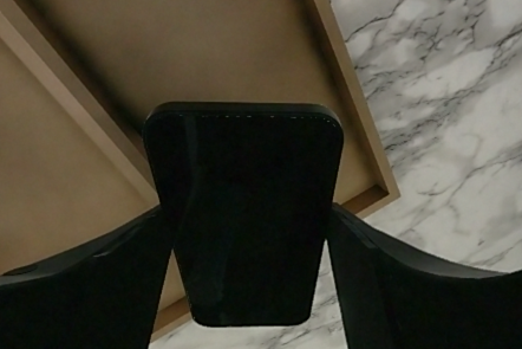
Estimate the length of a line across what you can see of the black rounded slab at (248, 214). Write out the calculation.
Actual size ~ 7.0 cm
Edges: (164, 213), (329, 216)
Size in the image = sqrt((329 - 164)**2 + (216 - 213)**2) = 165 px
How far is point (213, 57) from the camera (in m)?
0.196
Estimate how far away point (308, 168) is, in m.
0.122
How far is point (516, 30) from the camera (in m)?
0.241
